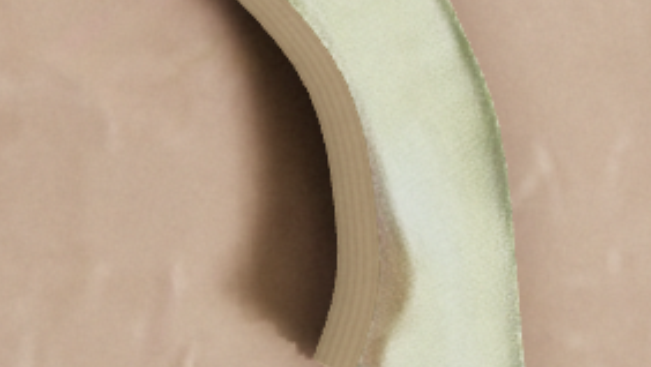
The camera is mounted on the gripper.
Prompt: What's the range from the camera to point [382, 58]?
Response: 185 millimeters from the camera.

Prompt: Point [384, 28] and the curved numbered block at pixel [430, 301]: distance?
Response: About 33 millimeters, straight-line.

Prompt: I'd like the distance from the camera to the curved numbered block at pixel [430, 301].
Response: 186 millimeters from the camera.

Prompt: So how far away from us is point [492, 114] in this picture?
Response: Depth: 188 millimeters.

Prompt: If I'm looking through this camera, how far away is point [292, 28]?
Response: Maybe 190 millimeters.

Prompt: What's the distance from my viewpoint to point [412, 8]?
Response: Estimated at 186 millimeters.

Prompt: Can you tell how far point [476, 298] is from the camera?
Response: 188 millimeters.

